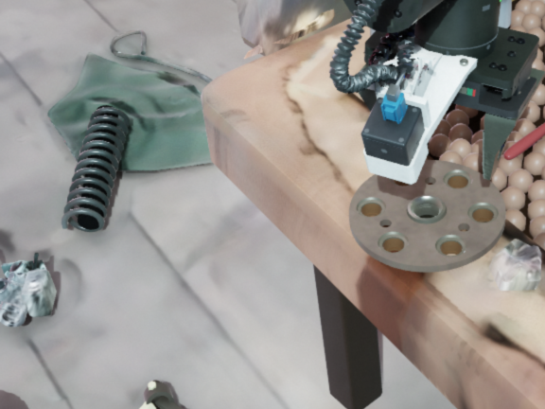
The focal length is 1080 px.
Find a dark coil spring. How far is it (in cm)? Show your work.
Location: (99, 168)
Endpoints: (76, 164), (116, 174)
Span in the image = √((116 - 76)² + (174 - 164)²) = 41 px
Physical span ≈ 5.7 cm
Distance = focal length × physical span / span in the image = 1080 × 5.7 / 41 = 150.1 cm
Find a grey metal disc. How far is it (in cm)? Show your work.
Location: (464, 203)
Endpoints: (354, 238), (502, 197)
Span in the image = √((502 - 354)² + (238 - 197)²) = 154 px
Physical span ≈ 11.7 cm
Distance = focal length × physical span / span in the image = 1080 × 11.7 / 154 = 82.1 cm
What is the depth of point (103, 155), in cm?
152.1
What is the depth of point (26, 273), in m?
1.369
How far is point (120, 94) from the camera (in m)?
1.704
